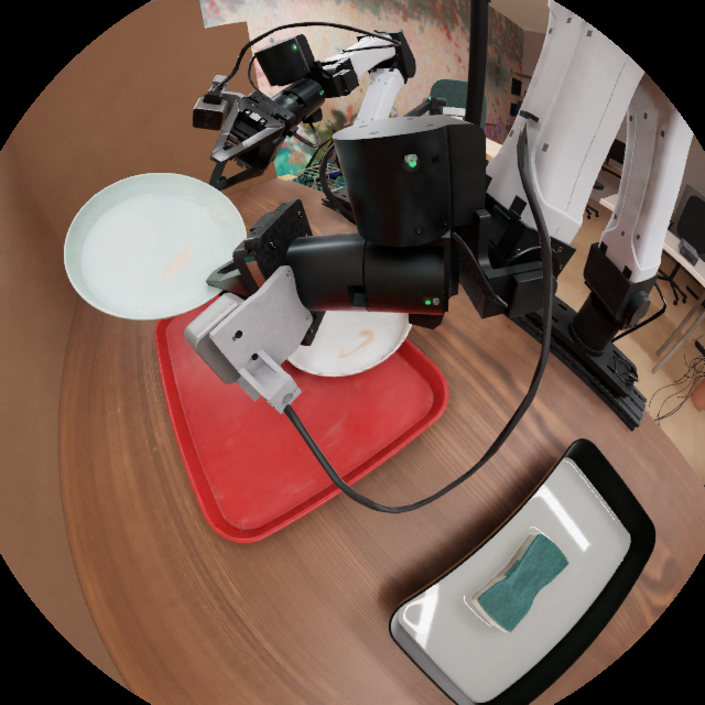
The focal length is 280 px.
The tray located at (572, 501) has a depth from the camera of 205 millimeters.
The real-world distance between the tray located at (572, 501) and point (272, 145) is approximately 529 millimeters.
Point (438, 545) is at a depth of 210 millimeters.
